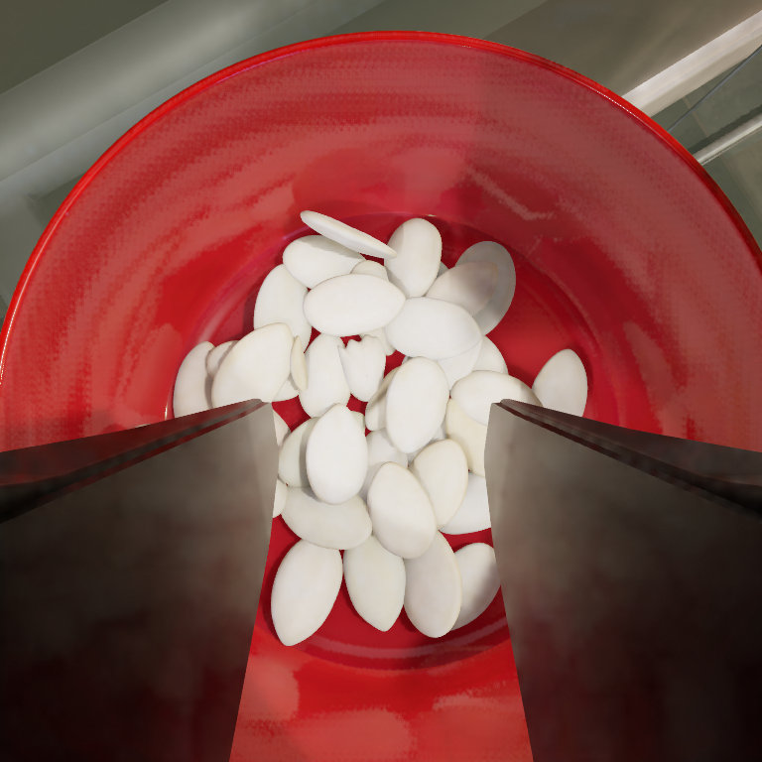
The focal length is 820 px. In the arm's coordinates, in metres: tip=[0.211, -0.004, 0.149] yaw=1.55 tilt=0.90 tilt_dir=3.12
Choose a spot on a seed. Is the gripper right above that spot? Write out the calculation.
Seed: pixel (334, 468)
Spot straight below the gripper: (378, 443)
Offset right in the image ≈ -0.009 m
Offset up in the image ≈ -0.005 m
Image right, in the arm's axes = (cos(yaw), sin(yaw)) = (cos(1.55), sin(1.55)) = (0.021, 1.000)
Image up, in the arm's axes = (-sin(yaw), cos(yaw)) = (-1.000, 0.021)
Move = offset right · image right + offset up · image up = -0.009 · (0.021, 1.000) + (-0.005) · (-1.000, 0.021) = (0.005, -0.009) m
Target = tip + move = (0.211, -0.004) + (0.005, -0.009) = (0.216, -0.013) m
Distance to move = √(0.005² + (-0.009)²) = 0.010 m
Lined up (within 0.02 m)? 0.010 < 0.02, so yes
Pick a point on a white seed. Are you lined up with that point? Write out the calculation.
White seed: pixel (401, 508)
Spot straight below the gripper: (378, 443)
Offset right in the image ≈ 0.004 m
Offset up in the image ≈ -0.012 m
Image right, in the arm's axes = (cos(yaw), sin(yaw)) = (cos(1.55), sin(1.55)) = (0.021, 1.000)
Image up, in the arm's axes = (-sin(yaw), cos(yaw)) = (-1.000, 0.021)
Move = offset right · image right + offset up · image up = 0.004 · (0.021, 1.000) + (-0.012) · (-1.000, 0.021) = (0.012, 0.004) m
Target = tip + move = (0.211, -0.004) + (0.012, 0.004) = (0.223, 0.000) m
Distance to move = √(0.012² + 0.004²) = 0.013 m
Lined up (within 0.02 m)? 0.013 < 0.02, so yes
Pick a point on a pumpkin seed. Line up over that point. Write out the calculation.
Pumpkin seed: pixel (306, 597)
Spot straight below the gripper: (378, 443)
Offset right in the image ≈ -0.014 m
Offset up in the image ≈ -0.029 m
Image right, in the arm's axes = (cos(yaw), sin(yaw)) = (cos(1.55), sin(1.55)) = (0.021, 1.000)
Image up, in the arm's axes = (-sin(yaw), cos(yaw)) = (-1.000, 0.021)
Move = offset right · image right + offset up · image up = -0.014 · (0.021, 1.000) + (-0.029) · (-1.000, 0.021) = (0.029, -0.015) m
Target = tip + move = (0.211, -0.004) + (0.029, -0.015) = (0.240, -0.019) m
Distance to move = √(0.029² + (-0.015)²) = 0.033 m
Lined up to begin with (within 0.02 m)? 0.033 ≥ 0.02, so no
